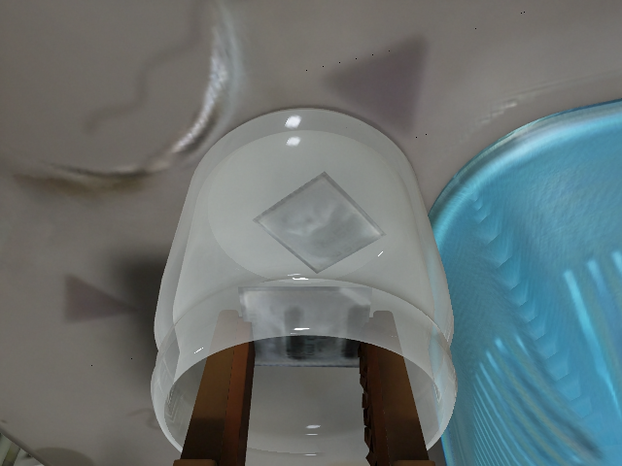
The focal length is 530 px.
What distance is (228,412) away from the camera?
10.1 cm

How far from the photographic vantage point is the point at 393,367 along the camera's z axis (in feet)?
0.353

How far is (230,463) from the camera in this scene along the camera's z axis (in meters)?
0.094

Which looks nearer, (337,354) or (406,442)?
(406,442)

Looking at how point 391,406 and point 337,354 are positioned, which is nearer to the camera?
point 391,406

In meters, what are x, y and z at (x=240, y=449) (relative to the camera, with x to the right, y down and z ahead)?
(-0.013, 0.040, 0.099)

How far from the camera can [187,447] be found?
0.313 ft

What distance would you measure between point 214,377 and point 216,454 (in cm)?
1.6

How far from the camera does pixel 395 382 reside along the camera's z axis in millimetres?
105

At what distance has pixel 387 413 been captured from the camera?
100 millimetres

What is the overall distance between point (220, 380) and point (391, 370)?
0.112ft

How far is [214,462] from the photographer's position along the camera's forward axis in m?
0.090

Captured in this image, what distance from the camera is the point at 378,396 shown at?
4.07 inches

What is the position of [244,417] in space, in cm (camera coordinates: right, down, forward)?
(-1.3, 3.6, 10.4)

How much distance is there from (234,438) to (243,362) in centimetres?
1.6
